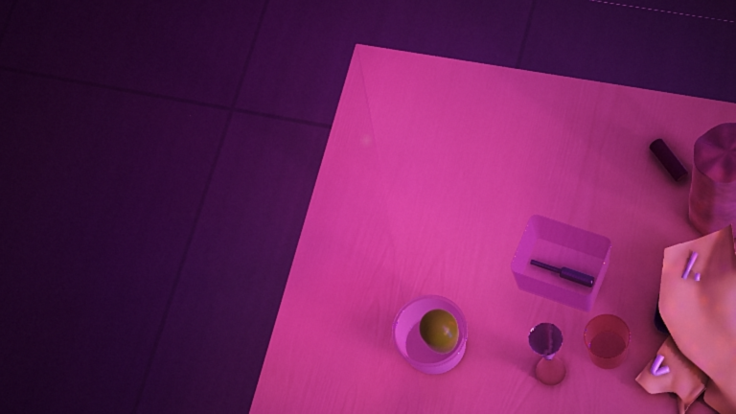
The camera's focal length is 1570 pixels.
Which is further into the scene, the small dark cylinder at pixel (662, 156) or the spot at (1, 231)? The spot at (1, 231) sits farther back.
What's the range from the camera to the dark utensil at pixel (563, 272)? The depth is 2.40 meters.
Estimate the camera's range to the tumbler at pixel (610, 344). That's 2.36 meters.
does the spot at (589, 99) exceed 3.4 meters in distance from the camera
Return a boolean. False
